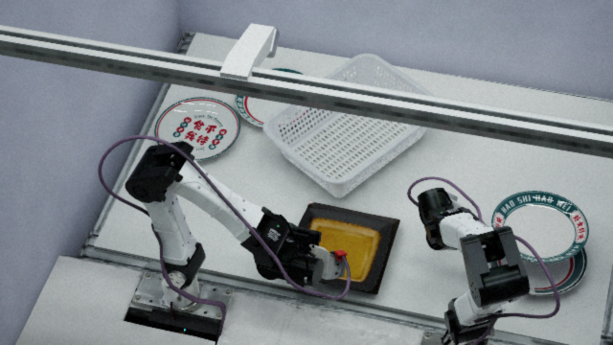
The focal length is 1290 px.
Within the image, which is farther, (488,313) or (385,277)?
(385,277)

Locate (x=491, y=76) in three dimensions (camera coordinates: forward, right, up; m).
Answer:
(3.120, 0.447, 0.232)

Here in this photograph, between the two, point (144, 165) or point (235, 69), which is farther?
point (144, 165)

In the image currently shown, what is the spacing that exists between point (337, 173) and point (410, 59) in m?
0.39

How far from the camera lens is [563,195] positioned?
9.450 ft

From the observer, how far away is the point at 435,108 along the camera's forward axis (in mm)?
1668

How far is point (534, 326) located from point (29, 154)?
108.5 cm

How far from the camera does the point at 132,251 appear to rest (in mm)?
2828

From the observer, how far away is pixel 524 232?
2713 mm

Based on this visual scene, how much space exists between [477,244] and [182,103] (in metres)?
1.06

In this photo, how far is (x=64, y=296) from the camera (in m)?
2.75

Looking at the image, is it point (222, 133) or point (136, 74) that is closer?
point (136, 74)

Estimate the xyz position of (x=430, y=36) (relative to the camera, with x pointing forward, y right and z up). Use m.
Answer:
(3.076, 0.295, 0.323)

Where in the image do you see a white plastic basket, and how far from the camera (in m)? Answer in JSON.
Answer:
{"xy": [371, 163], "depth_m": 2.824}

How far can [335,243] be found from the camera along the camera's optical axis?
279.5cm

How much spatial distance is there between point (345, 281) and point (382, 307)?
97 mm

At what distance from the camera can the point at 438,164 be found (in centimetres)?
295.6

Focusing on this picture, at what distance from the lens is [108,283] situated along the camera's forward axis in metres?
2.77
